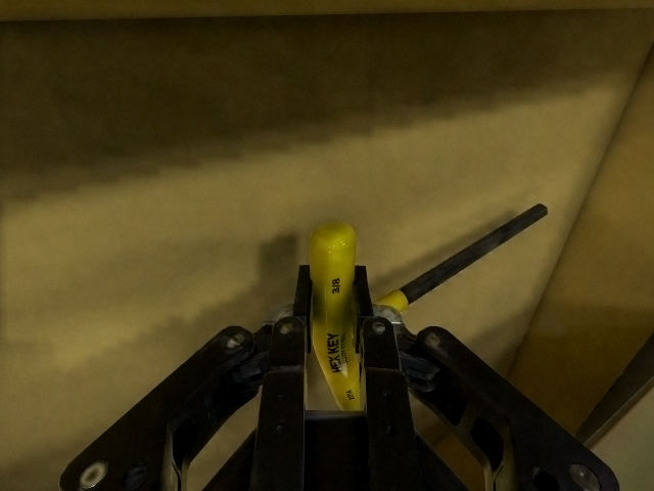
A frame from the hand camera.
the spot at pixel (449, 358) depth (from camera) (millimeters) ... 102
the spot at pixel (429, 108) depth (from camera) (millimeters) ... 167
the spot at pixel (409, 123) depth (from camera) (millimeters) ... 165
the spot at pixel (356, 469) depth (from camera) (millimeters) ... 76
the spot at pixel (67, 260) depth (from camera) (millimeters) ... 117
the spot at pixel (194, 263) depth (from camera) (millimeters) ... 142
